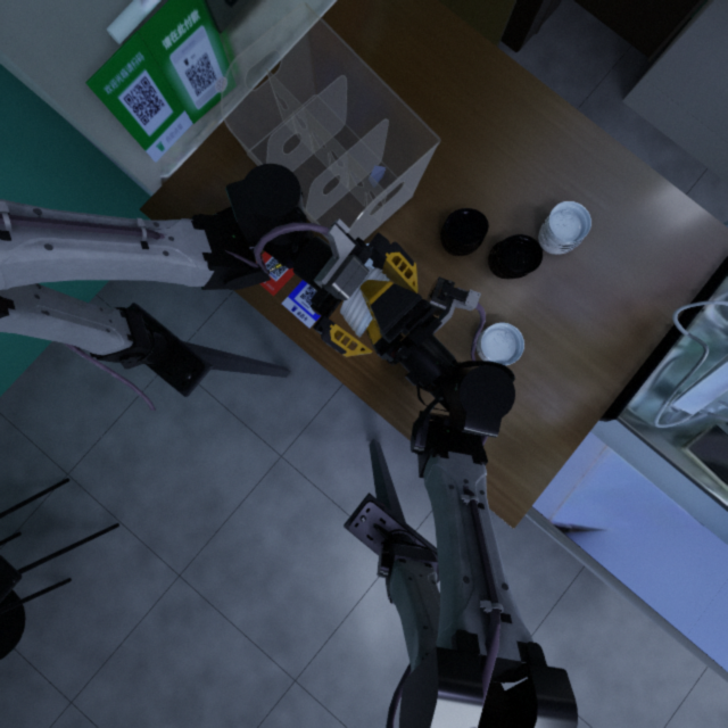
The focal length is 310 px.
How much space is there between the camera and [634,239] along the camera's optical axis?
0.67 meters

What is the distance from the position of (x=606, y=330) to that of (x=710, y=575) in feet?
1.96

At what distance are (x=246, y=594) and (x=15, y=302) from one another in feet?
6.01

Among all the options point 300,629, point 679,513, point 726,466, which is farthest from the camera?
point 300,629

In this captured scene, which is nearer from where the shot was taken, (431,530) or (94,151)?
(94,151)

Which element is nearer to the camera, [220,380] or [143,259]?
[143,259]

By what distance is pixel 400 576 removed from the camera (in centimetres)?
43.1

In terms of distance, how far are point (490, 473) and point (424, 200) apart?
0.59m

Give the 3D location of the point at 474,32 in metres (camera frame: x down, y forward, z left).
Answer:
(-0.745, 0.698, -0.249)

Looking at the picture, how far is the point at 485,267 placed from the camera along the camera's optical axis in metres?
0.66

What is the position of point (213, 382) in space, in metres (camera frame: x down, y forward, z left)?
(0.102, 1.689, 0.820)

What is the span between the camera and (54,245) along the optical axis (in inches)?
10.13

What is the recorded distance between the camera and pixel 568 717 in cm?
19.6

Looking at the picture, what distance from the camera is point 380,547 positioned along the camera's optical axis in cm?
60.1

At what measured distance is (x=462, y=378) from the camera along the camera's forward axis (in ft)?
1.04

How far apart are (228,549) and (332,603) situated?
2.013 feet

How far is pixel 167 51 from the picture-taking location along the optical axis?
49.3cm

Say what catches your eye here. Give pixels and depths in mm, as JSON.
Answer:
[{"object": "clear divided organizer", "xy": [337, 167], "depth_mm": 569}, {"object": "black lid", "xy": [464, 225], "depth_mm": 623}, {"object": "white lid", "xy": [510, 349], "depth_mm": 609}, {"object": "green code sign", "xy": [188, 69], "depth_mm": 533}]
